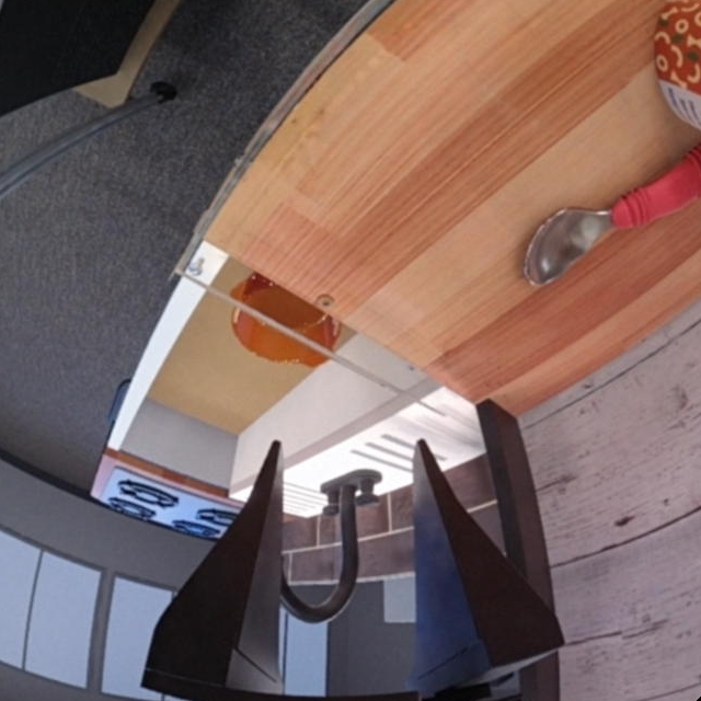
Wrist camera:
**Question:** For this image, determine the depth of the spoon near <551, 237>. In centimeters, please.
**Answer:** 13.1

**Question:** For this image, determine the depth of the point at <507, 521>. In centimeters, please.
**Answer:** 17.9

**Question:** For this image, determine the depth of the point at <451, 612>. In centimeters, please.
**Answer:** 7.3

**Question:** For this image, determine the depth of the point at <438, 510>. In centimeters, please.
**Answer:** 9.0

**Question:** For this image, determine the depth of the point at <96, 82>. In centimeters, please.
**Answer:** 29.4

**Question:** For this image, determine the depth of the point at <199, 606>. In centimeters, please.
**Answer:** 6.0

